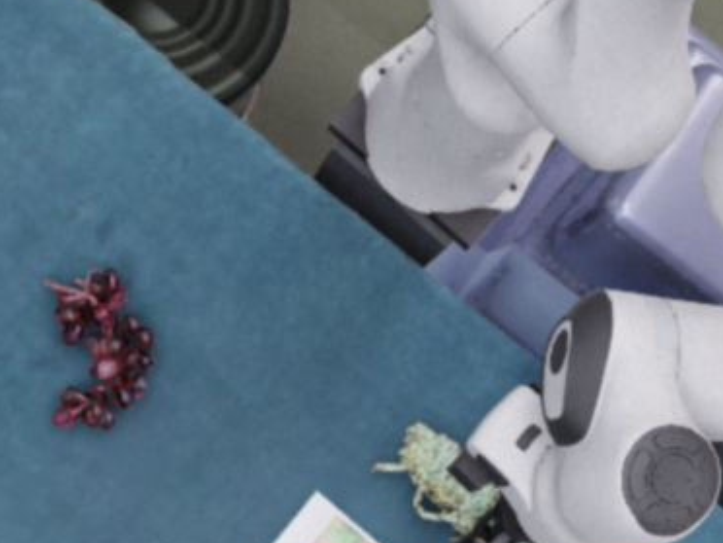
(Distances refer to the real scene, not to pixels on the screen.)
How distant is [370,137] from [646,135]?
0.387 meters

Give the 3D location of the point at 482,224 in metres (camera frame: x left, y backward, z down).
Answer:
(-0.112, -1.379, -0.043)

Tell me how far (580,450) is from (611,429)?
3.8 cm

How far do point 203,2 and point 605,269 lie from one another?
22.10 inches

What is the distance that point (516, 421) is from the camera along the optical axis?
109.1cm

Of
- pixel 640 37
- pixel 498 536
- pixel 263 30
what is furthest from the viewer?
pixel 263 30

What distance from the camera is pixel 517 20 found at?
1027mm

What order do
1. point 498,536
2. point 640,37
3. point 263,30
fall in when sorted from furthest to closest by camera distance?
1. point 263,30
2. point 498,536
3. point 640,37

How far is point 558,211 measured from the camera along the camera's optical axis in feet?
5.038

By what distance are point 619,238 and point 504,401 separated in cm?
36.3

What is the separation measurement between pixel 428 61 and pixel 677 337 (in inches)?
12.85

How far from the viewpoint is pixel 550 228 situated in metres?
1.543

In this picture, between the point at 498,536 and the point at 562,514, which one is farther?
the point at 498,536

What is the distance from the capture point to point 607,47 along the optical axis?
0.983 metres

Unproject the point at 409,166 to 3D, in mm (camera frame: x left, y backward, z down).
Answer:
(-42, -1322, -92)

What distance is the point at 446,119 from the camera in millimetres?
1202

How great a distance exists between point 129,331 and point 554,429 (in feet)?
1.410

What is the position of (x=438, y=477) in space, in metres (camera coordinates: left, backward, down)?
(-0.067, -1.302, 0.179)

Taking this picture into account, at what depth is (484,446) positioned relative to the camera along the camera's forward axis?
1.083m

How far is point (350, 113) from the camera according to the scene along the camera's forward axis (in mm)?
1376

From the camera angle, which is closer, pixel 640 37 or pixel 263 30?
pixel 640 37

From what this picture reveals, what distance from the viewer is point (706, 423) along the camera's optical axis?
102.4 cm
